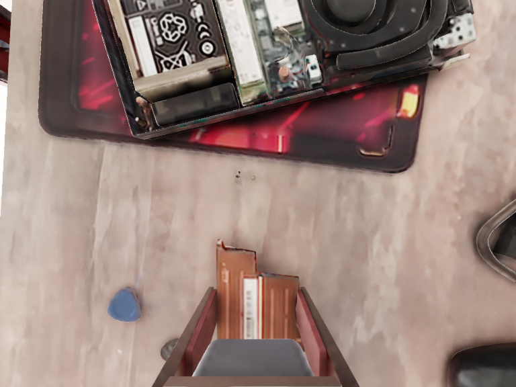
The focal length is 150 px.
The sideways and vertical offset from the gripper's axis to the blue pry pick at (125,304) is one hundred fifteen millimetres to the left and nineteen millimetres down.
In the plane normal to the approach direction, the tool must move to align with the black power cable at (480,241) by one hundred eighty-eight millimetres to the right and thirty-nine millimetres up.
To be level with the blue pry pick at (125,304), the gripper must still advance twenty-three millimetres.
